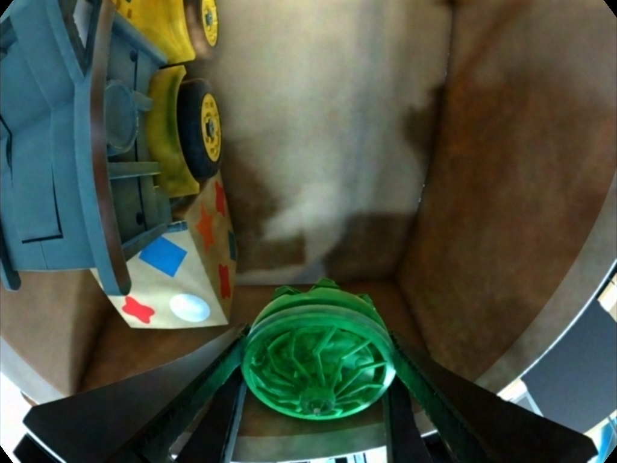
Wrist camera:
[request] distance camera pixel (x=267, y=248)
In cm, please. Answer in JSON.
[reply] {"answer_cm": 13.6}
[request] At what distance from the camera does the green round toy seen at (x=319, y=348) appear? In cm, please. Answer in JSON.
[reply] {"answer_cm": 6.5}
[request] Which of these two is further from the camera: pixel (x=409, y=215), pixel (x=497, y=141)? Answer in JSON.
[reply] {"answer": "pixel (x=409, y=215)"}
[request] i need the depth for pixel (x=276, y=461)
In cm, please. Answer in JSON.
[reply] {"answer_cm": 7.1}
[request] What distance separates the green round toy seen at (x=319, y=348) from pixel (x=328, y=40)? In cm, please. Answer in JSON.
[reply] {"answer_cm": 11.0}
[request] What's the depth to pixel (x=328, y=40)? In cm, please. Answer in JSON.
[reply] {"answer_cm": 8.5}
